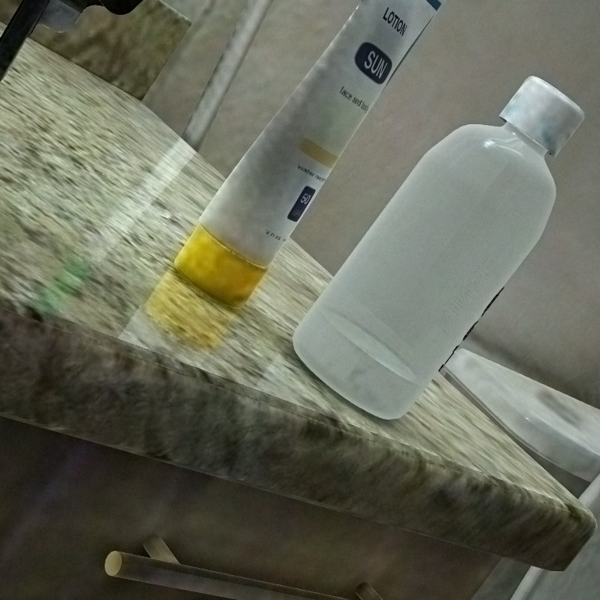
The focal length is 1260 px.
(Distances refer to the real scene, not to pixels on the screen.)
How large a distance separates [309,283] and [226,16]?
38.3cm

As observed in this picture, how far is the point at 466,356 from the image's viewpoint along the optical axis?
1.45 meters

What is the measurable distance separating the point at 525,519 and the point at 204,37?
1.908 ft

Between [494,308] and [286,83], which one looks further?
[494,308]

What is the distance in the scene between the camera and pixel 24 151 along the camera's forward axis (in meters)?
0.59

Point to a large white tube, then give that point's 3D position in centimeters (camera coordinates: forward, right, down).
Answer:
[290,187], at (55.1, -0.4, -4.9)

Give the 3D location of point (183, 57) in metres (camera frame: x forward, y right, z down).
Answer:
(1.062, -0.098, -0.204)

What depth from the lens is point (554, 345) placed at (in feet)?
5.21

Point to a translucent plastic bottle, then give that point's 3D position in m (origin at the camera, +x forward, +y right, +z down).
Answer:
(443, 263), at (0.532, 0.061, -0.015)

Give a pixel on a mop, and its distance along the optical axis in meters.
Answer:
(257, 18), 0.999 meters

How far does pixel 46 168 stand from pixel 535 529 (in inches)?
11.79

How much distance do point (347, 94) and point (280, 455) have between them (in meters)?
0.16

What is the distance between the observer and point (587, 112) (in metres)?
1.38

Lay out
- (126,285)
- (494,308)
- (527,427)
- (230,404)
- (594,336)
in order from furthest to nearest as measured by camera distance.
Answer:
(594,336), (494,308), (527,427), (126,285), (230,404)

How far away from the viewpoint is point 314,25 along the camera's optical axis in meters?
1.12

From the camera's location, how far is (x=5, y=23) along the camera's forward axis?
93.8 cm

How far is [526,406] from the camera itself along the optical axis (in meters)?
1.39

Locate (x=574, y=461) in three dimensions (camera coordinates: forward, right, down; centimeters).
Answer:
(139.2, 30.3, 17.8)

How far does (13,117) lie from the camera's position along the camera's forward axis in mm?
647

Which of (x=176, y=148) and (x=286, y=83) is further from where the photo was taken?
(x=286, y=83)
